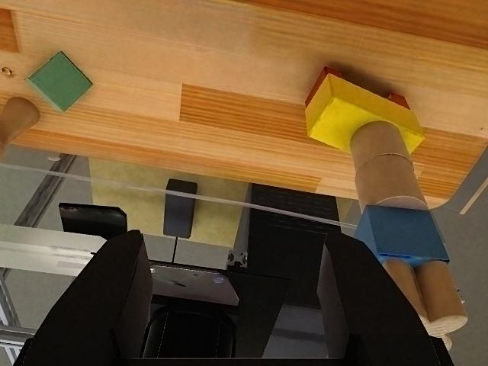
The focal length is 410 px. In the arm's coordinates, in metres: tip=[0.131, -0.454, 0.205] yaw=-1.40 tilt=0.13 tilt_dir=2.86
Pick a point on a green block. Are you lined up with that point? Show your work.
Green block: at (66, 88)
Where the gripper would land: (255, 40)
Error right in the image ~ -0.126 m
Error up in the image ~ -0.030 m
Image right, in the arm's axes = (cos(yaw), sin(yaw)) = (cos(-1.40), sin(-1.40)) = (0.170, -0.985)
Image up, in the arm's axes = (-sin(yaw), cos(yaw)) = (0.985, 0.170)
Move = error right * image right + error up * image up = -0.126 * (0.170, -0.985) + (-0.030) * (0.985, 0.170) = (-0.051, 0.119) m
Goal = tip + move = (0.131, -0.454) + (-0.051, 0.119) = (0.080, -0.335) m
Distance to move = sqrt((-0.051)**2 + 0.119**2) = 0.129 m
Lined up (within 0.02 m)? 0.129 >= 0.02, so no
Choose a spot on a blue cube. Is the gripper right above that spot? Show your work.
Blue cube: at (386, 229)
Where the gripper would land: (255, 40)
Error right in the image ~ 0.060 m
Error up in the image ~ -0.025 m
Image right, in the arm's axes = (cos(yaw), sin(yaw)) = (cos(-1.40), sin(-1.40)) = (0.170, -0.985)
Image up, in the arm's axes = (-sin(yaw), cos(yaw)) = (0.985, 0.170)
Move = error right * image right + error up * image up = 0.060 * (0.170, -0.985) + (-0.025) * (0.985, 0.170) = (-0.014, -0.063) m
Goal = tip + move = (0.131, -0.454) + (-0.014, -0.063) = (0.117, -0.517) m
Distance to move = sqrt((-0.014)**2 + (-0.063)**2) = 0.065 m
Lined up (within 0.02 m)? 0.065 >= 0.02, so no
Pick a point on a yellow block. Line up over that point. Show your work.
Yellow block: at (327, 113)
Where the gripper would land: (255, 40)
Error right in the image ~ 0.042 m
Error up in the image ~ -0.015 m
Image right, in the arm's axes = (cos(yaw), sin(yaw)) = (cos(-1.40), sin(-1.40)) = (0.170, -0.985)
Image up, in the arm's axes = (-sin(yaw), cos(yaw)) = (0.985, 0.170)
Move = error right * image right + error up * image up = 0.042 * (0.170, -0.985) + (-0.015) * (0.985, 0.170) = (-0.008, -0.044) m
Goal = tip + move = (0.131, -0.454) + (-0.008, -0.044) = (0.123, -0.498) m
Distance to move = sqrt((-0.008)**2 + (-0.044)**2) = 0.045 m
Lined up to begin with (within 0.02 m)? 0.045 >= 0.02, so no
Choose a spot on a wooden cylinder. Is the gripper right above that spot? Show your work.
Wooden cylinder: at (389, 178)
Where the gripper would land: (255, 40)
Error right in the image ~ 0.065 m
Error up in the image ~ -0.020 m
Image right, in the arm's axes = (cos(yaw), sin(yaw)) = (cos(-1.40), sin(-1.40)) = (0.170, -0.985)
Image up, in the arm's axes = (-sin(yaw), cos(yaw)) = (0.985, 0.170)
Move = error right * image right + error up * image up = 0.065 * (0.170, -0.985) + (-0.020) * (0.985, 0.170) = (-0.009, -0.067) m
Goal = tip + move = (0.131, -0.454) + (-0.009, -0.067) = (0.122, -0.521) m
Distance to move = sqrt((-0.009)**2 + (-0.067)**2) = 0.068 m
Lined up (within 0.02 m)? 0.068 >= 0.02, so no
